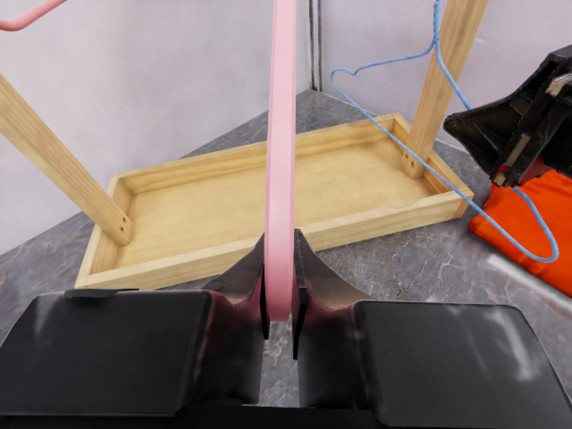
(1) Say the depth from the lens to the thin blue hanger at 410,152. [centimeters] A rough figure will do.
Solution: Approximately 37 centimeters.
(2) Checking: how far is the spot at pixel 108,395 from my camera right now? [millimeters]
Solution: Approximately 26 millimeters.
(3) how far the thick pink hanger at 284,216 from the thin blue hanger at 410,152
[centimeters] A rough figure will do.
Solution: Approximately 35 centimeters.
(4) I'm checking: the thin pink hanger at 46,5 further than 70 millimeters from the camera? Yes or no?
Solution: Yes.
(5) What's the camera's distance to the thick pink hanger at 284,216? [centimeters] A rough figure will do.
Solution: Approximately 7 centimeters.
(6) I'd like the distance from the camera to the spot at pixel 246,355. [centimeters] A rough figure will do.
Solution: Approximately 6 centimeters.
